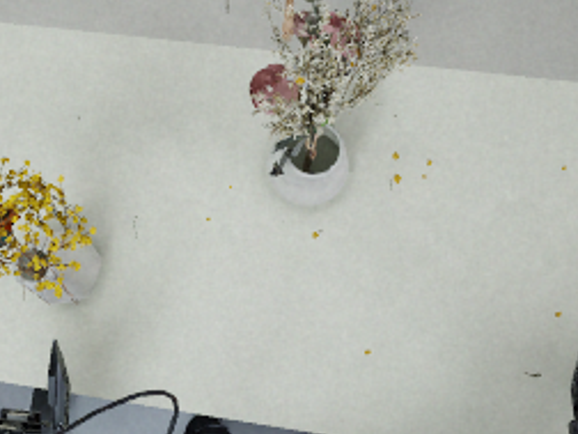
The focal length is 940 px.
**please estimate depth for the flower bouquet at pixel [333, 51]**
Its depth is about 0.688 metres.

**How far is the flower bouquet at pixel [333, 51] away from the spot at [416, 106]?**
Roughly 0.334 metres in a straight line.

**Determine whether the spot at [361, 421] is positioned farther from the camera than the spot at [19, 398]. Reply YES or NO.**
NO

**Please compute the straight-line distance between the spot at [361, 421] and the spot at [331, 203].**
About 0.222 metres apart.

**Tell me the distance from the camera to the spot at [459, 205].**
1.001 metres or so.

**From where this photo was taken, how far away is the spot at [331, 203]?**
0.998 metres from the camera.

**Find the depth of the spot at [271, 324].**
The spot at [271, 324] sits about 0.988 metres away.

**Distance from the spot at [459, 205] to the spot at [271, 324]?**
That's roughly 0.226 metres.

